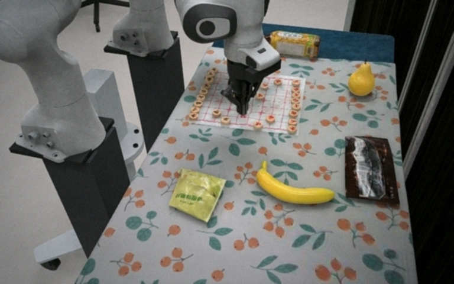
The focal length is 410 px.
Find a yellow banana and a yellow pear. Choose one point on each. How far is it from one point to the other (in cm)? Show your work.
Yellow banana: pixel (314, 197), depth: about 87.9 cm
Yellow pear: pixel (357, 81), depth: about 114.6 cm
Difference in the image plane: about 33.8 cm
Depth difference = 114.6 - 87.9 = 26.7 cm
Distance = sqrt(difference in the image plane^2 + depth difference^2) = sqrt(33.8^2 + 26.7^2) = 43.1 cm
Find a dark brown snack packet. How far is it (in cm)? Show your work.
Position in the image: (364, 151)
Opposite edges: (344, 170), (394, 170)
Size in the image = 394 - 344 = 50 px
Actual size: about 11.3 cm
Distance from the camera = focal length * actual size / size in the image = 410 * 11.3 / 50 = 92.7 cm
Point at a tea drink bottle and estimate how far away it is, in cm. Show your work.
Position in the image: (277, 38)
Opposite edges: (289, 54), (292, 32)
Size in the image = sqrt((292 - 289)^2 + (54 - 32)^2) = 22 px
Actual size: about 7.1 cm
Distance from the camera = focal length * actual size / size in the image = 410 * 7.1 / 22 = 132.3 cm
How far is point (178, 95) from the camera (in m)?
1.552
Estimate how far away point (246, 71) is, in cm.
89.3
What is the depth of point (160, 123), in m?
1.568
